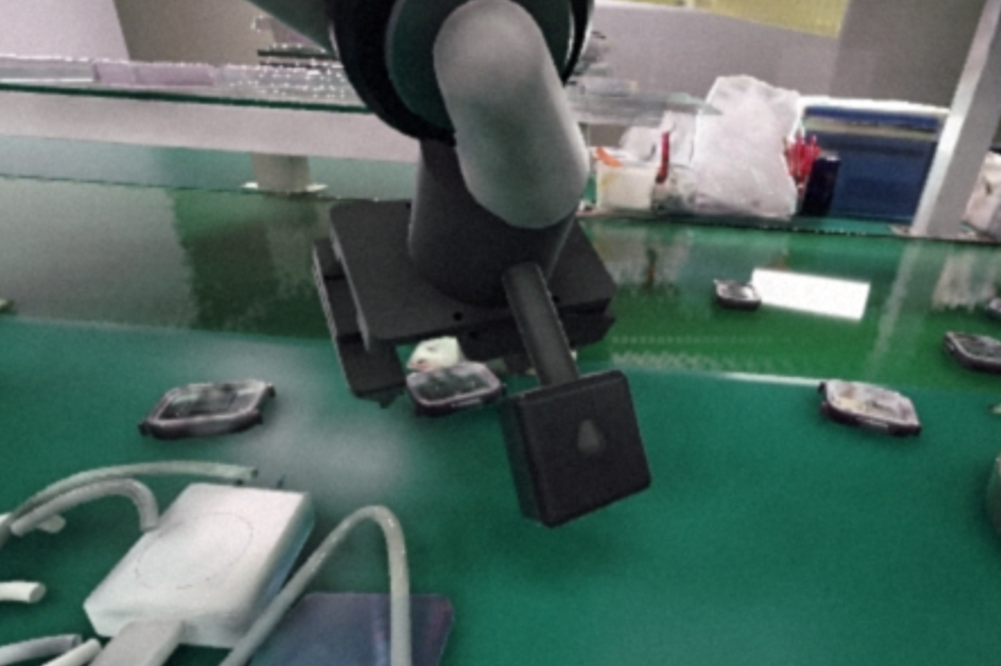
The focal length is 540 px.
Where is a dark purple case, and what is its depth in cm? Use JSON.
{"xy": [446, 393], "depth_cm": 28.4}
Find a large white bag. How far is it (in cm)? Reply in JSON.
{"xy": [760, 125], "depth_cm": 71.8}
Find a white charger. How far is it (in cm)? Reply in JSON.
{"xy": [209, 574], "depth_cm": 17.1}
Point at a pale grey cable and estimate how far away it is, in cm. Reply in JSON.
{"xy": [127, 655], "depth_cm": 14.7}
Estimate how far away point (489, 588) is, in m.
0.190
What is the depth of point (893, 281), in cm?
53.7
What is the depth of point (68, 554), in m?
0.193
